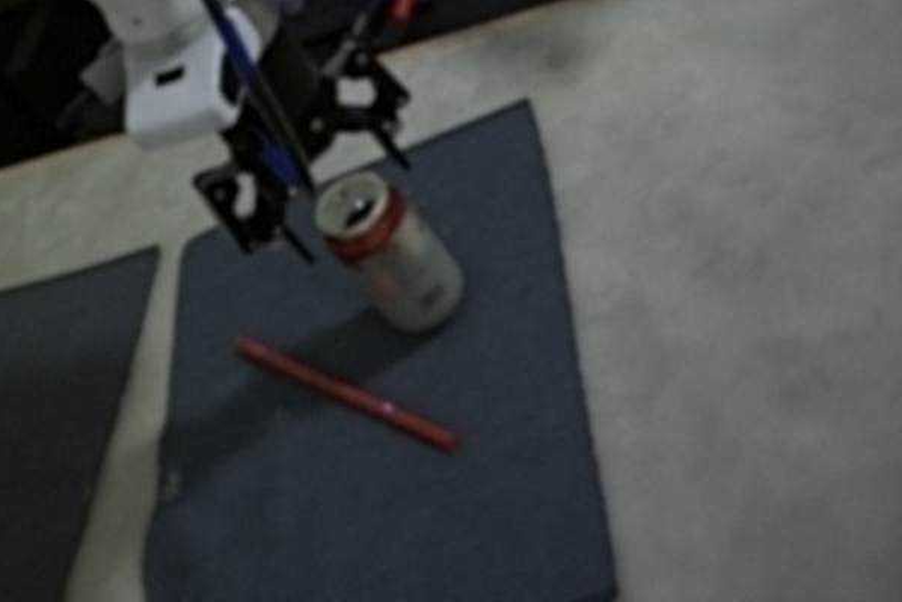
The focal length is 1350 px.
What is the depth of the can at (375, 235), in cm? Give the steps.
Actual span ~ 12.5 cm
Endpoints: (336, 183), (442, 322)
Span in pixels = sqrt((442 - 336)**2 + (322 - 183)**2) = 175 px
Depth = focal length * actual span / span in pixels = 1350 * 12.5 / 175 = 96.4 cm
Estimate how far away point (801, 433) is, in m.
0.774
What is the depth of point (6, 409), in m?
1.162
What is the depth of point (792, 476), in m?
0.761
